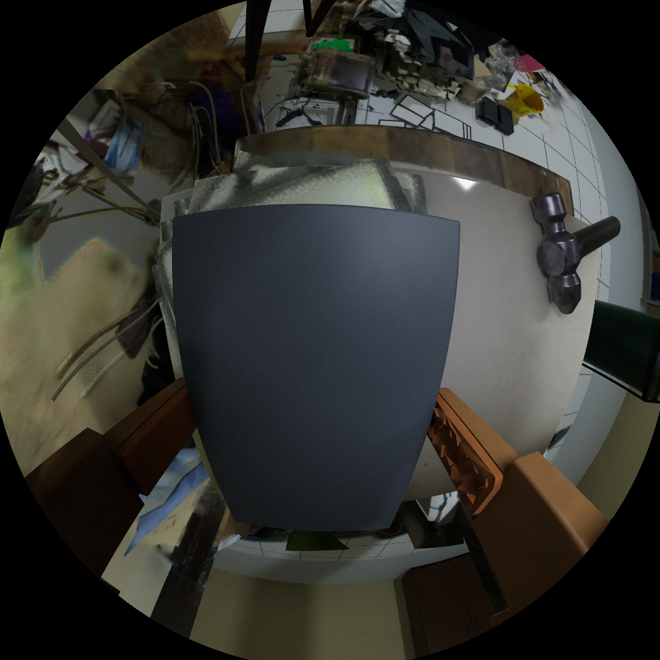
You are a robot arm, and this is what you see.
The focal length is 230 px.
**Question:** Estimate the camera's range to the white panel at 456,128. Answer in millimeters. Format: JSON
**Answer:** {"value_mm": 554}

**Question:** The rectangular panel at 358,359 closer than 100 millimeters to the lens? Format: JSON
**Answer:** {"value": true}

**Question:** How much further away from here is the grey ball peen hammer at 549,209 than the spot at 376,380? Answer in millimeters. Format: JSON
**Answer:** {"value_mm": 34}

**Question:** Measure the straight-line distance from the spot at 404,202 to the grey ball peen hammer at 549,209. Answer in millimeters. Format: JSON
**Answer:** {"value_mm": 109}

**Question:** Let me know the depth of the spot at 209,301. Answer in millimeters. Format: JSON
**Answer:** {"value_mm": 48}

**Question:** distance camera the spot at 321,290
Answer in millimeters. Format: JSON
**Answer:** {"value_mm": 47}

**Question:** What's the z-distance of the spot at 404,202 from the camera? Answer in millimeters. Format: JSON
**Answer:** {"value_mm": 85}

